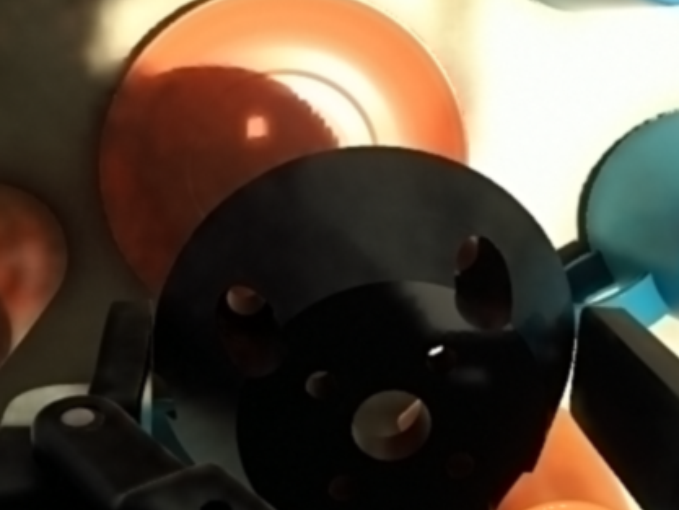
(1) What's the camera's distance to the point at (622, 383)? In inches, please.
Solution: 6.1 inches
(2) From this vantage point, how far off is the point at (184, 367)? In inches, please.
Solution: 5.9 inches
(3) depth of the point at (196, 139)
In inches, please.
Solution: 9.6 inches
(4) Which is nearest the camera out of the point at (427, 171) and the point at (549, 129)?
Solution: The point at (427, 171)
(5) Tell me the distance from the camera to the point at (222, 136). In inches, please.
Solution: 9.6 inches
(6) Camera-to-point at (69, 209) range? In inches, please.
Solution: 9.8 inches
